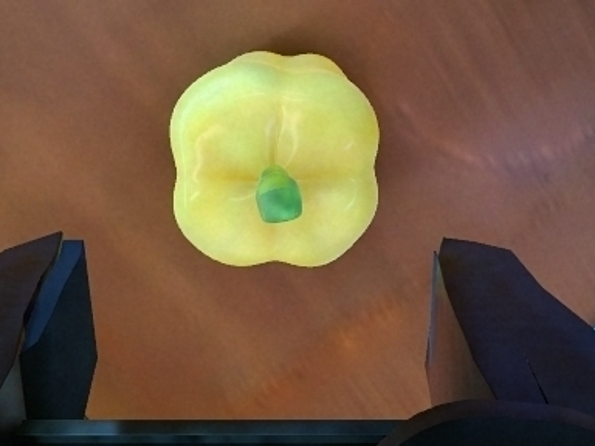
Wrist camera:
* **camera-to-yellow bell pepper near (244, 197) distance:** 7.7 inches
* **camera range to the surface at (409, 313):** 10.4 inches
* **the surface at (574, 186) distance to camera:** 9.8 inches
